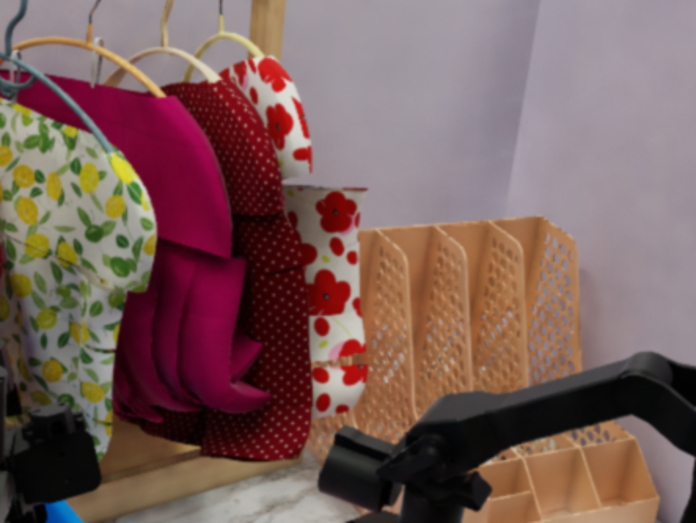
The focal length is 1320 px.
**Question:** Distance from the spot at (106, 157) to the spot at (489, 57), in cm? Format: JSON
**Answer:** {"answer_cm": 70}

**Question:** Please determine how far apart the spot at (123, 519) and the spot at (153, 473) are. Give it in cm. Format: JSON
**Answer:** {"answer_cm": 6}

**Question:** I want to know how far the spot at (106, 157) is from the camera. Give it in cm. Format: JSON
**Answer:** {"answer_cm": 125}

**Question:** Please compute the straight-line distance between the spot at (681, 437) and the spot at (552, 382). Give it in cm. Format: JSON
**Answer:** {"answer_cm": 13}

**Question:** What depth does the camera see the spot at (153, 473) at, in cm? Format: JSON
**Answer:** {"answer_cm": 147}

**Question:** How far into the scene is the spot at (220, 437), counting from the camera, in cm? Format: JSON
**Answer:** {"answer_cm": 136}

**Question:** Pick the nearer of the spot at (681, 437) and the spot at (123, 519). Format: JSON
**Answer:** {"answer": "spot at (681, 437)"}

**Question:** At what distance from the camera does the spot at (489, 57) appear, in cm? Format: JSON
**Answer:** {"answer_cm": 178}

